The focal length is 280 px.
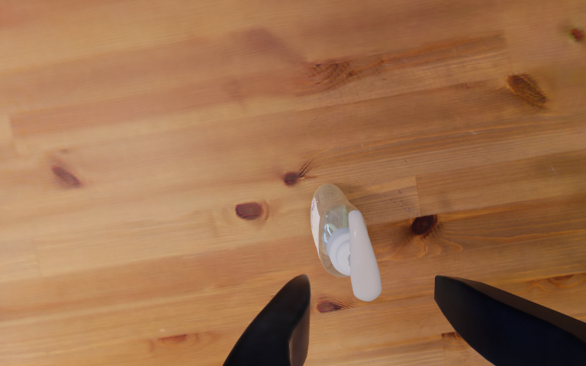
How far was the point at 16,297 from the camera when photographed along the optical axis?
33.5cm

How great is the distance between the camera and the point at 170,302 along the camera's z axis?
332 mm

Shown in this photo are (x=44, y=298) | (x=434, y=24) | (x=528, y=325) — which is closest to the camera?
(x=528, y=325)

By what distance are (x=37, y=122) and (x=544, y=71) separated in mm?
573

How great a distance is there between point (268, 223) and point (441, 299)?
21.8 centimetres

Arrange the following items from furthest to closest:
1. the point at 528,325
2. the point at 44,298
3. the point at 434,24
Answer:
the point at 44,298, the point at 434,24, the point at 528,325

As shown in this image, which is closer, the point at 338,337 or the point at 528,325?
the point at 528,325

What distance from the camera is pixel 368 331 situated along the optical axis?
331 millimetres

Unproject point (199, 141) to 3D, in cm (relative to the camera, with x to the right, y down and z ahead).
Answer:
(-10.6, -4.7, 32.3)

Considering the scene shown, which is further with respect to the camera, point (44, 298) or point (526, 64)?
point (44, 298)

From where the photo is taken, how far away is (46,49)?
320 mm

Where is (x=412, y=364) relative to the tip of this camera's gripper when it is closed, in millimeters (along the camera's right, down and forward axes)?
(101, 161, 195)

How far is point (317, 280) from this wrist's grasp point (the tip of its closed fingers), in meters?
0.20

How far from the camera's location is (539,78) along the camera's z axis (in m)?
0.32

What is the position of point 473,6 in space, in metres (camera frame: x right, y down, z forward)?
(0.198, -0.194, 0.312)

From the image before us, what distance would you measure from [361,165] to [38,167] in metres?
0.37

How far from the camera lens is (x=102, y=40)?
0.32 meters

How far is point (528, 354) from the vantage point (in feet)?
0.29

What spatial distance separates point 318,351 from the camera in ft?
1.09

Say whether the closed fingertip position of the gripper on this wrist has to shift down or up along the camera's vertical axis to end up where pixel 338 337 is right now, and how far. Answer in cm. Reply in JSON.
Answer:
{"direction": "down", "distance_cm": 12.9}

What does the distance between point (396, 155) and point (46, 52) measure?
41.2 centimetres

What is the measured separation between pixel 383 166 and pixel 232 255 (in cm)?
20.1

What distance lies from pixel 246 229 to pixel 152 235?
0.11 metres

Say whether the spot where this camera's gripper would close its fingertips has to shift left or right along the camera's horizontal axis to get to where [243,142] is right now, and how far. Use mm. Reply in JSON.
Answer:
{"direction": "left", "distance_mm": 96}

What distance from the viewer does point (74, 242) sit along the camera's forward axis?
1.084 feet

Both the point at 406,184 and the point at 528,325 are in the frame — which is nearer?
the point at 528,325

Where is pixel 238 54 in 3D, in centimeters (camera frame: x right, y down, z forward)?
(-6.1, -14.4, 31.8)
